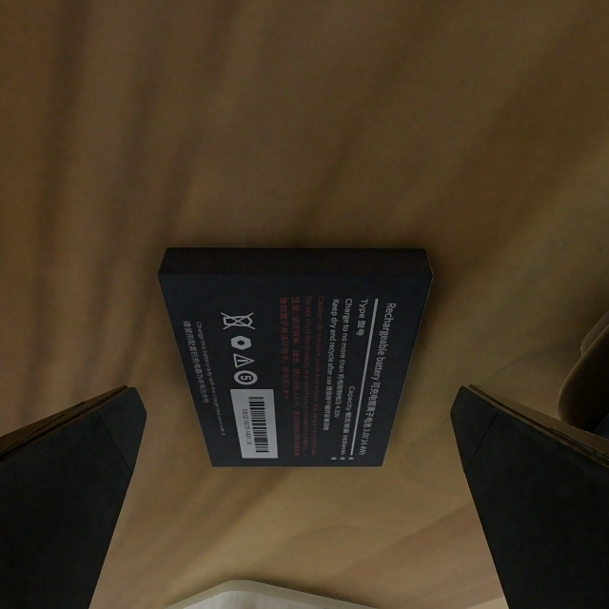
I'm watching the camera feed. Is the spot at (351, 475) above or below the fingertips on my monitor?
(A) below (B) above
(A) below
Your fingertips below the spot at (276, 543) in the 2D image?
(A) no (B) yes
(A) no
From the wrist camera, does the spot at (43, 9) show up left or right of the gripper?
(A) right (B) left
(B) left
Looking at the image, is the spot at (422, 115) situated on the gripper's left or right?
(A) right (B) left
(A) right
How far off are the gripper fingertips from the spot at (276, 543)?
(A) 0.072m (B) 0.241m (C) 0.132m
(C) 0.132m
